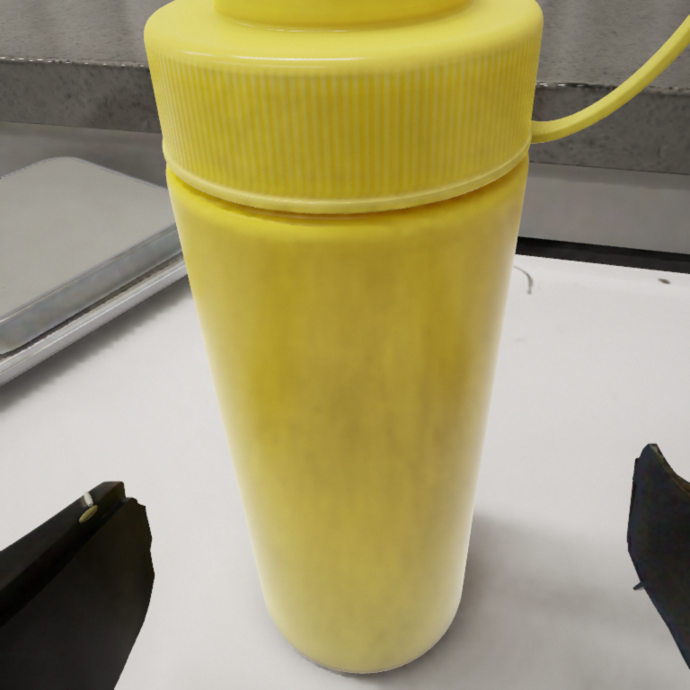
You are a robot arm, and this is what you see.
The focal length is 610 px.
Of the two, point (73, 610) and point (671, 7), which one is farther back?
point (671, 7)
Quick sanity check: point (470, 75) more than 6.9 in out from the camera?
No
Check: point (441, 153) nearer than 2 in to camera?
No
Does the camera see point (262, 292) at a greater distance than point (420, 48)?
Yes
Let me know the depth of point (424, 274). Give it in inches.
3.5
